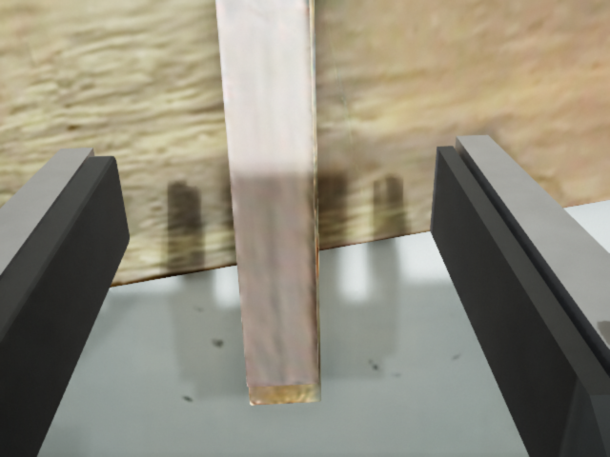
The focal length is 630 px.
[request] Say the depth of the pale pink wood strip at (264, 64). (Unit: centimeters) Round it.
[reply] About 13 cm
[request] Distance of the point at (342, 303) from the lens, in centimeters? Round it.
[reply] About 20 cm
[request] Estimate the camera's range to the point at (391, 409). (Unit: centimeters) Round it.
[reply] About 22 cm
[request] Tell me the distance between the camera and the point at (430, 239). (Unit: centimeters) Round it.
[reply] About 19 cm
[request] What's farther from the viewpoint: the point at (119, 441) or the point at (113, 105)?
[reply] The point at (119, 441)
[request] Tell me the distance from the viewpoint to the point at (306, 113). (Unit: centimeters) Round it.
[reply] About 14 cm
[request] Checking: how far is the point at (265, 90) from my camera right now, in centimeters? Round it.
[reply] About 14 cm
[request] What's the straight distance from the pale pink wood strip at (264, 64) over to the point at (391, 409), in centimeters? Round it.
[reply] About 14 cm
